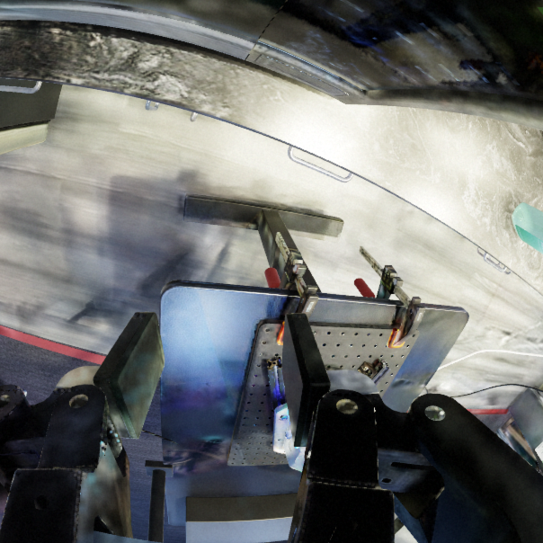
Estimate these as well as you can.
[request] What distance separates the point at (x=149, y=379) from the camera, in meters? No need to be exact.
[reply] 0.08 m.
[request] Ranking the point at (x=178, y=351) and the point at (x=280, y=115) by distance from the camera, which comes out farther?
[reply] The point at (x=178, y=351).
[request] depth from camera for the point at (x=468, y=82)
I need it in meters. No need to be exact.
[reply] 0.10 m.
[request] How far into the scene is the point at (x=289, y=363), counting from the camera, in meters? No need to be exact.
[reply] 0.09 m.
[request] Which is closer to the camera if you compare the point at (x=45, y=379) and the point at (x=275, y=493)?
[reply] The point at (x=275, y=493).
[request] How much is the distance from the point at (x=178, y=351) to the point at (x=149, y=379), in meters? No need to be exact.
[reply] 0.42 m.
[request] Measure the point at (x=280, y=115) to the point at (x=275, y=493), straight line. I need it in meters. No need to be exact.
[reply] 1.02 m.
